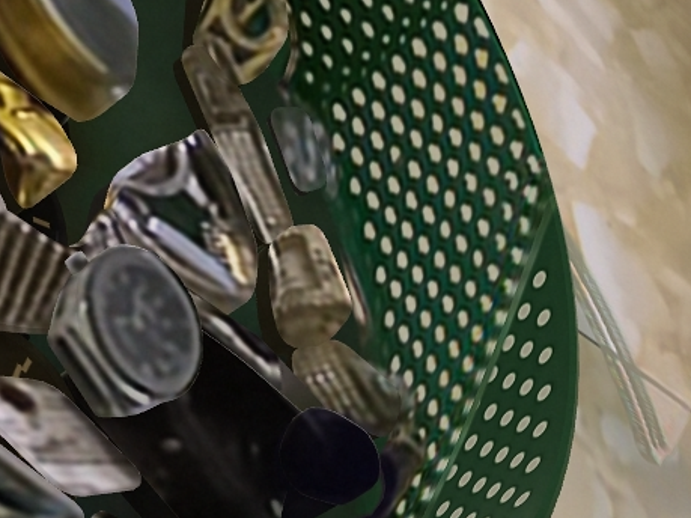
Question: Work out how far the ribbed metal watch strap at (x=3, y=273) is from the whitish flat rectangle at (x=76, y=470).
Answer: 1.2 inches

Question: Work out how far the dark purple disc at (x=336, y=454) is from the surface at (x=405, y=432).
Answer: 1.3 inches

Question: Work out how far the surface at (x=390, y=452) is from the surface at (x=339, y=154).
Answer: 2.8 inches

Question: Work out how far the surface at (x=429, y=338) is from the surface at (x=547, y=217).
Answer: 1.4 inches

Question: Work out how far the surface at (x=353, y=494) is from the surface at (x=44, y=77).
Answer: 3.4 inches

